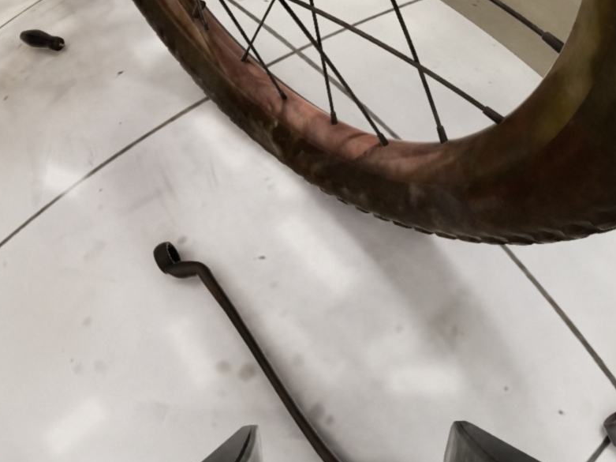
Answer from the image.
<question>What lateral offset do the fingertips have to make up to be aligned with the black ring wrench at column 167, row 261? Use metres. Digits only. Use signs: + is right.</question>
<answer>-0.102</answer>
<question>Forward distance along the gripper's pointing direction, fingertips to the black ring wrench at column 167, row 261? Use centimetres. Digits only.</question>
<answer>17.8</answer>
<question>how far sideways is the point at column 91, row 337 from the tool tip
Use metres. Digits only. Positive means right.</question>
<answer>-0.163</answer>
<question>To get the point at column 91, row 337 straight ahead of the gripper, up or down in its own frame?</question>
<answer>down</answer>
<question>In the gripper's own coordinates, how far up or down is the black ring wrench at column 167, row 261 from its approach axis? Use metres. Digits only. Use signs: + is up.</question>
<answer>-0.013</answer>
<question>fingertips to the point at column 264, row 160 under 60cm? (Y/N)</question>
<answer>Y</answer>
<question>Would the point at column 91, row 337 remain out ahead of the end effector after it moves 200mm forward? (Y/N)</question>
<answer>N</answer>
